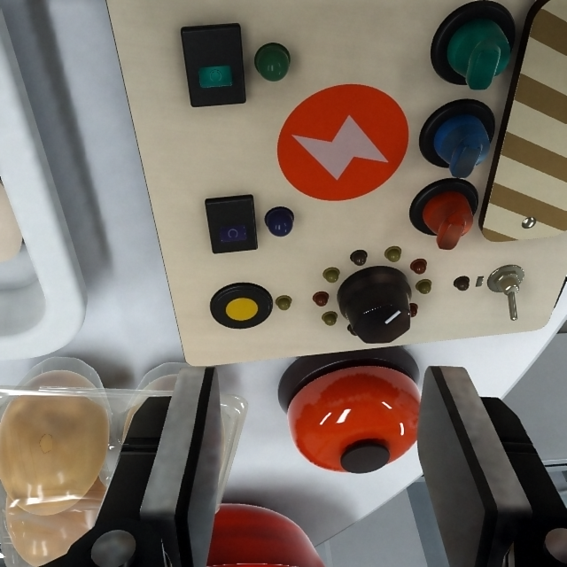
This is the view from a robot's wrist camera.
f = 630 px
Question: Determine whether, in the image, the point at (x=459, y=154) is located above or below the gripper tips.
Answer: above

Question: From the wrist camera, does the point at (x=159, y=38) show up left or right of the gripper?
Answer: left

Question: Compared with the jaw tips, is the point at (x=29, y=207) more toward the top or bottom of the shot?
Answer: top

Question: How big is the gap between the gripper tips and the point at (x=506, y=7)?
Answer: 11.8 cm

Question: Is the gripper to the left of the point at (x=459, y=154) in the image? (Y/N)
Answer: Y

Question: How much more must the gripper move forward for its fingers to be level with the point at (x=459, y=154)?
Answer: 7.6 cm

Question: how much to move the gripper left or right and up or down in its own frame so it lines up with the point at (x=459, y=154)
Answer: right by 4.3 cm, up by 2.8 cm

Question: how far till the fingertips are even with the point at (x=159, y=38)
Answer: 7.4 cm

